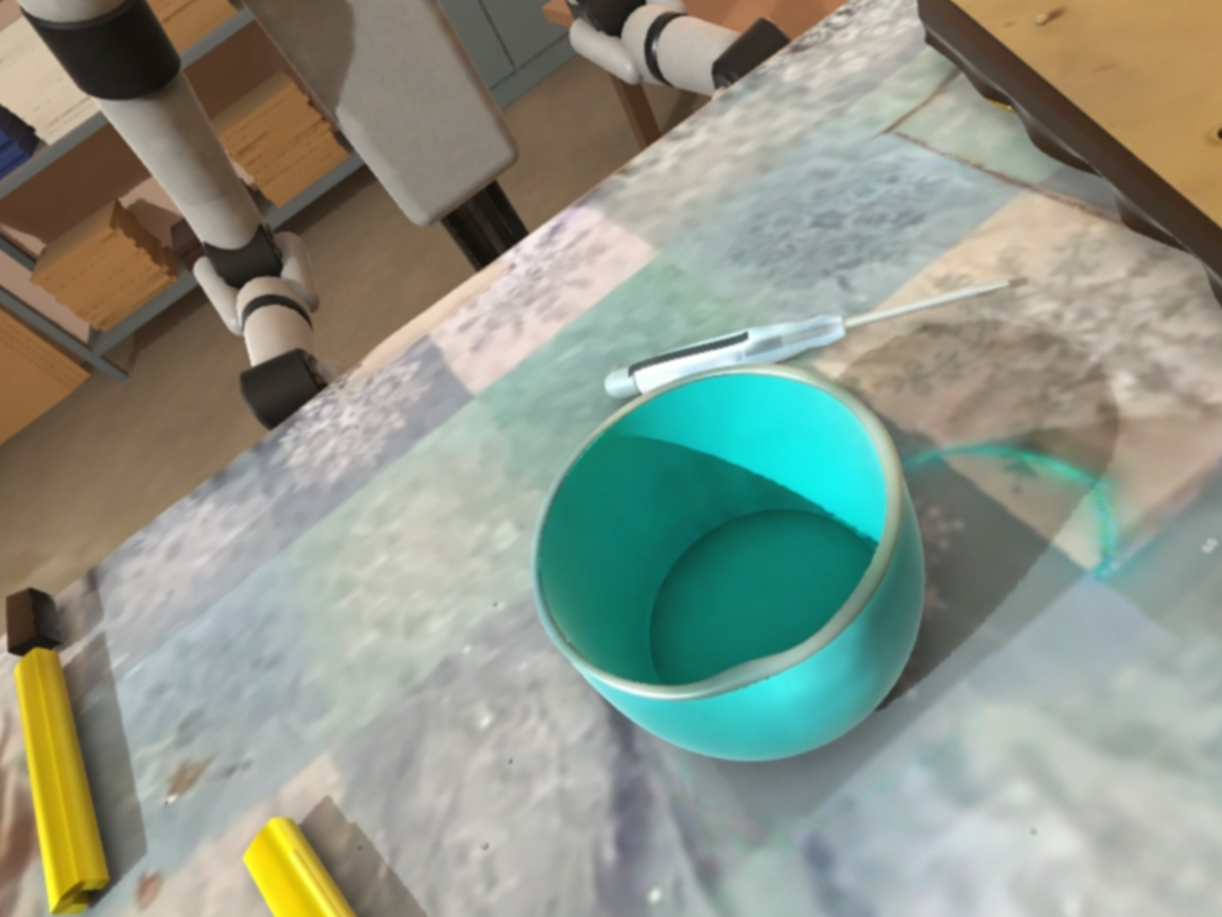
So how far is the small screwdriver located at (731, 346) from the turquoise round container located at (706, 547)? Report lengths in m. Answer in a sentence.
The actual distance between the small screwdriver located at (731, 346) and the turquoise round container located at (706, 547) is close to 0.066 m.
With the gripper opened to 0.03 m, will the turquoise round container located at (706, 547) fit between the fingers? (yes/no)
No
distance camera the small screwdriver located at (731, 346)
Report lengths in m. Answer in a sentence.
The camera is separated from the small screwdriver located at (731, 346) by 0.203 m.
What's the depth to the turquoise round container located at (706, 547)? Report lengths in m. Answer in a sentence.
The turquoise round container located at (706, 547) is at a depth of 0.178 m.
